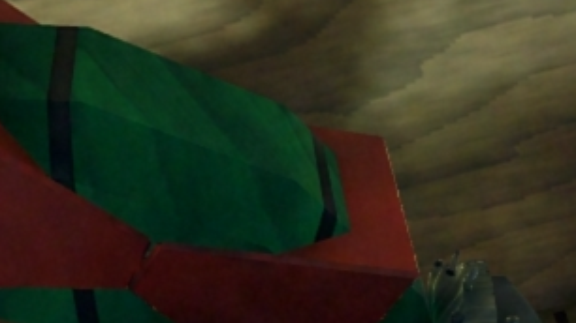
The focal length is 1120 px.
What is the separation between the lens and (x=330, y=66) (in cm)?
12.3

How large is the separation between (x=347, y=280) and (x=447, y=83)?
0.206 feet

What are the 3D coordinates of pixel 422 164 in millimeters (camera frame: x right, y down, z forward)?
(16, 0, 131)

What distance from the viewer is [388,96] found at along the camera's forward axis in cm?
12.6

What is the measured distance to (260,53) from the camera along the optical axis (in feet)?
0.399

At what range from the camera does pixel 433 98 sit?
4.97 inches

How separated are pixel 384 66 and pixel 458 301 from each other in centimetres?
5.3

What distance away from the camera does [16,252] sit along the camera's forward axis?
0.063m

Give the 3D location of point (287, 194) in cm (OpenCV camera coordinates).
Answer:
(0.0, 0.2, 6.5)

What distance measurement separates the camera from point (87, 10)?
0.118m

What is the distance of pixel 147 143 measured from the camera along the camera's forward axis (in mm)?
62

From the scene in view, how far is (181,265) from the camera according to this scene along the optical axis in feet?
0.211

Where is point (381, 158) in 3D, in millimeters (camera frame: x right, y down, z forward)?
(6, 0, 76)

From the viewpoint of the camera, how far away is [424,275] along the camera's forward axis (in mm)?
142
